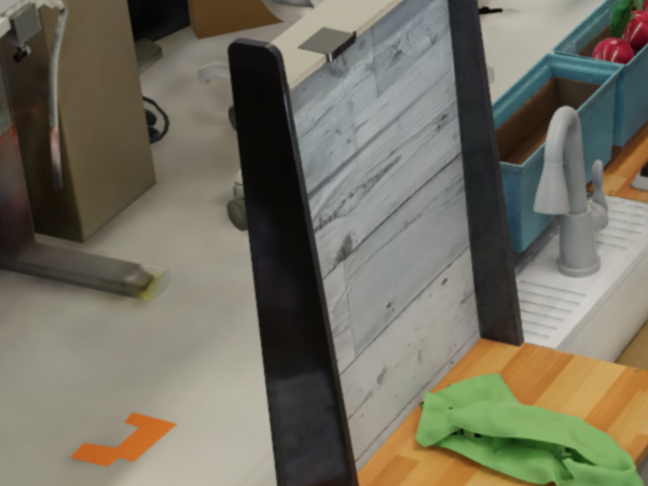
So how far away from us is the toy radish @ (621, 19) in this picture?
Answer: 2.69m.
how far apart the green cloth @ (493, 411) and the grey tap @ (560, 137)
Answer: 0.32m.
Work out how far the toy radish @ (621, 19) is from pixel (93, 261).
Answer: 1.33m.
Between the green cloth @ (493, 411) and pixel (635, 85), which is at greater depth?
Answer: Pixel (635, 85).
Which is closer: pixel (93, 261), the grey tap @ (560, 137)?
Answer: The grey tap @ (560, 137).
What's the depth to pixel (622, 142)?
Answer: 2.68m.
